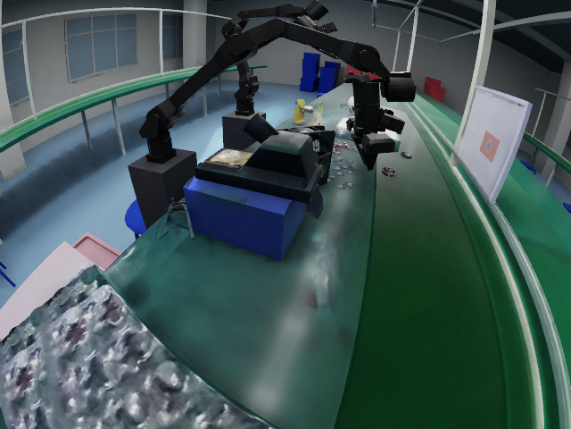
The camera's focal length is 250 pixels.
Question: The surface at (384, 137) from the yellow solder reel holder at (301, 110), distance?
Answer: About 545 millimeters.

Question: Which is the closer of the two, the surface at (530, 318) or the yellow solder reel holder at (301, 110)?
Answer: The surface at (530, 318).

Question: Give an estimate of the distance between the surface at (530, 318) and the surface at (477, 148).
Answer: About 490 millimeters.

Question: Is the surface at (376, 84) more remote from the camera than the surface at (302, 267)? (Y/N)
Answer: Y.

